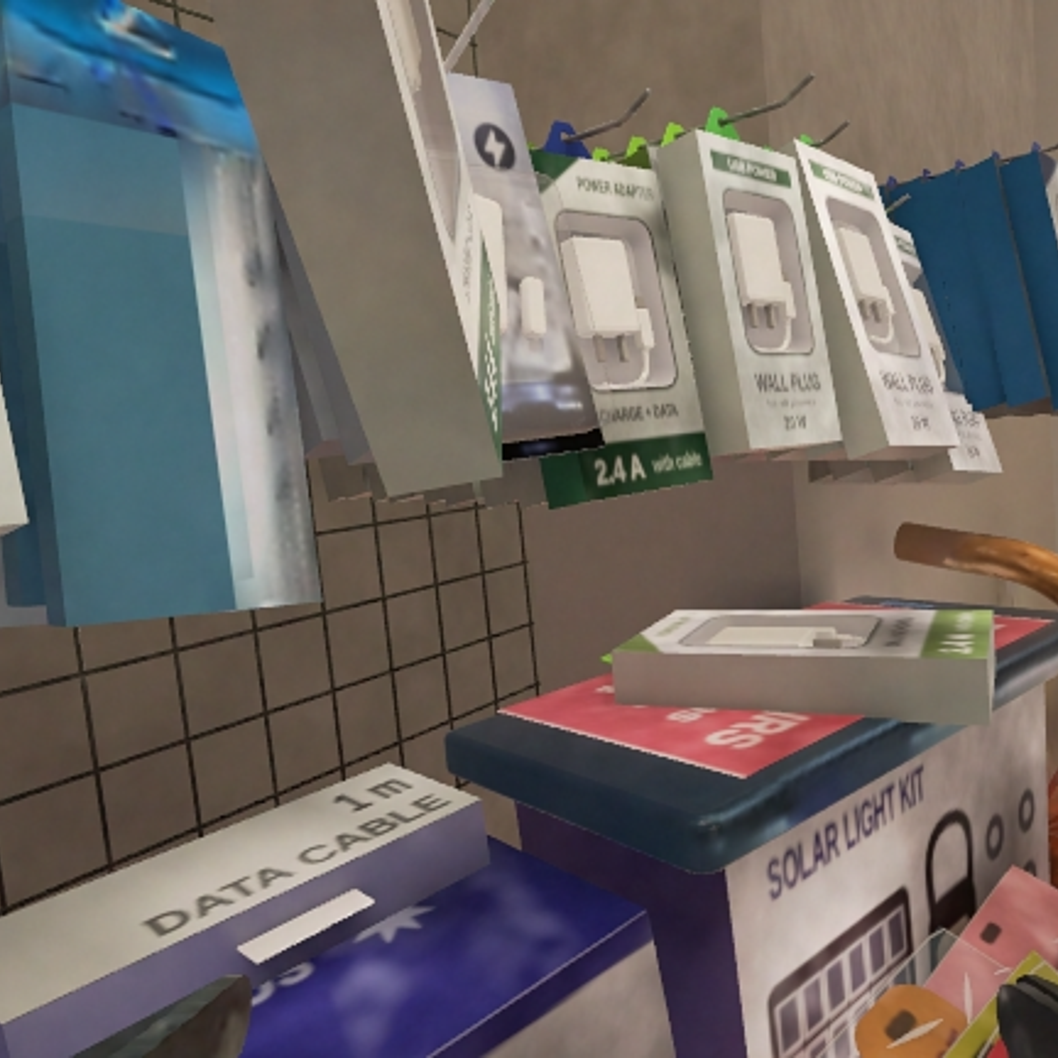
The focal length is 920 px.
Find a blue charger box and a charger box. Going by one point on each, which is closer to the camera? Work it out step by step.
Blue charger box: pixel (1056, 277), depth: about 63.5 cm
Charger box: pixel (831, 645), depth: about 39.9 cm
Compare the depths: 39.9 < 63.5
Answer: charger box
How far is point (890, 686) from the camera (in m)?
0.38
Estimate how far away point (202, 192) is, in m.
0.32
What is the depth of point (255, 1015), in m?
0.29
